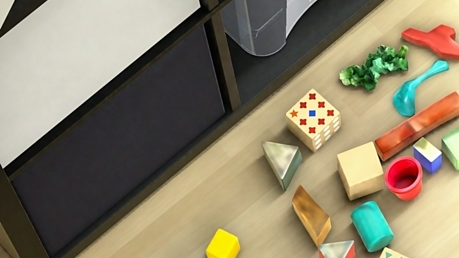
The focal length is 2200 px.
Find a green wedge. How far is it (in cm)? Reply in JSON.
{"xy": [284, 155], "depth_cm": 315.2}
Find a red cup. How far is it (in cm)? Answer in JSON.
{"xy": [403, 184], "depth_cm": 317.5}
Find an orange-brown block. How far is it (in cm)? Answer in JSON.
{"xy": [316, 229], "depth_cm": 310.5}
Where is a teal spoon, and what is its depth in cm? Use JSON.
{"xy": [408, 96], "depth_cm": 321.9}
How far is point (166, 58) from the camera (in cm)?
289.9
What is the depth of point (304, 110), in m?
3.171
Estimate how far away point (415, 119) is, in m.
3.179
